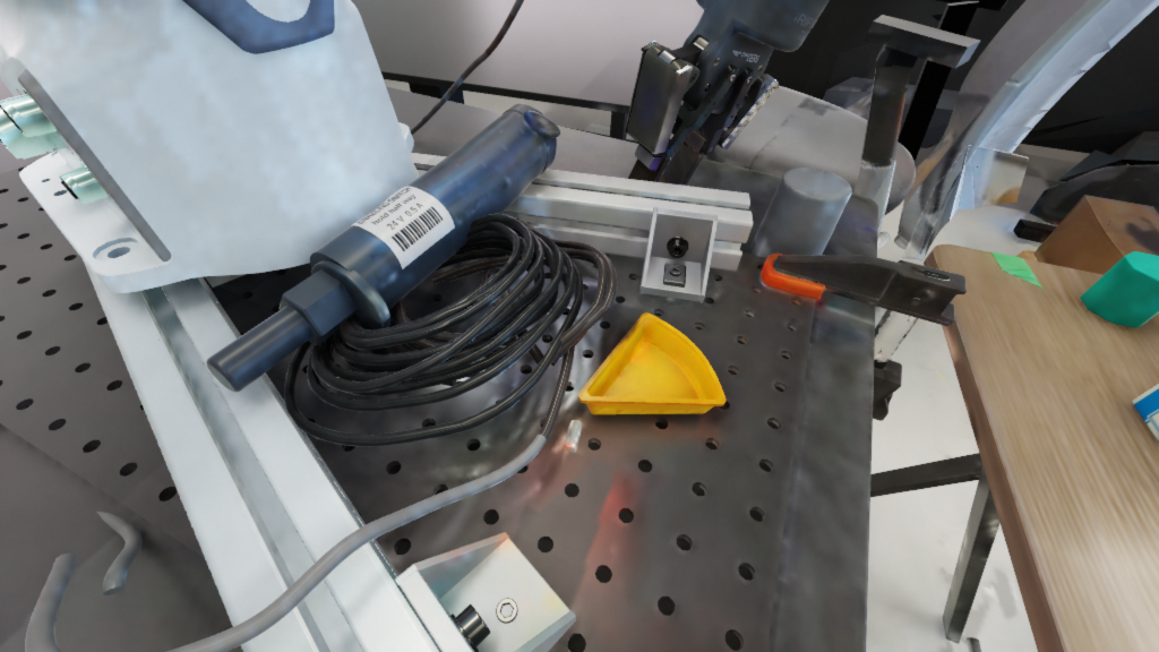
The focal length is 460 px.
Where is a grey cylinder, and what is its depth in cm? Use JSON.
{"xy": [810, 204], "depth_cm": 29.5}
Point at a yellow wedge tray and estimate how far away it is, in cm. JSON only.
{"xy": [641, 384], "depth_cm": 24.1}
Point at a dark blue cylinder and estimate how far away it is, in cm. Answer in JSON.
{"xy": [425, 220], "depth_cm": 22.7}
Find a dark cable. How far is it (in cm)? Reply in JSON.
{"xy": [580, 329], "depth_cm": 20.8}
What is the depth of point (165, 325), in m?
0.228
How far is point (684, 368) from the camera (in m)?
0.248
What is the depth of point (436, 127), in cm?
48.8
